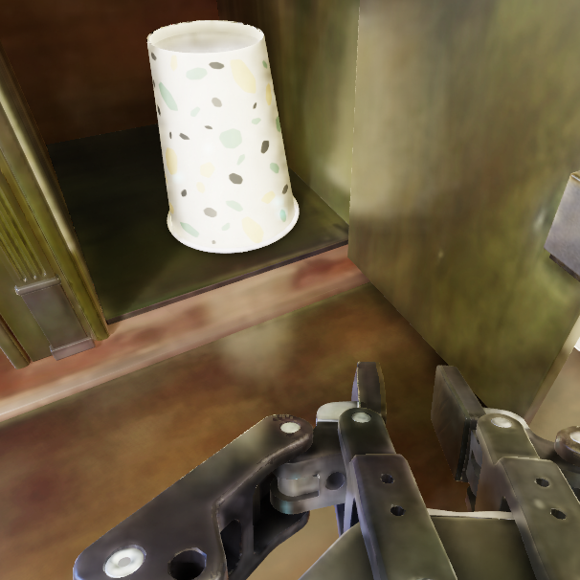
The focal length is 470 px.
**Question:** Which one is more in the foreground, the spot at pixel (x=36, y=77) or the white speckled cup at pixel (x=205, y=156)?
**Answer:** The white speckled cup at pixel (x=205, y=156).

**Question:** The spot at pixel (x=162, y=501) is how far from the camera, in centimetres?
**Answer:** 9.0 cm.

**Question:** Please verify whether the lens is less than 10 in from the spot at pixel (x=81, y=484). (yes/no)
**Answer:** Yes.

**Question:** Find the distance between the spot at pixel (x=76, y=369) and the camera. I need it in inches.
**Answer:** 9.7 in.

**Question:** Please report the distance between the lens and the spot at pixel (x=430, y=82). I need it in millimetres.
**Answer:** 184 mm.

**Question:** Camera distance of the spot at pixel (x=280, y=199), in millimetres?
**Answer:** 305 mm.

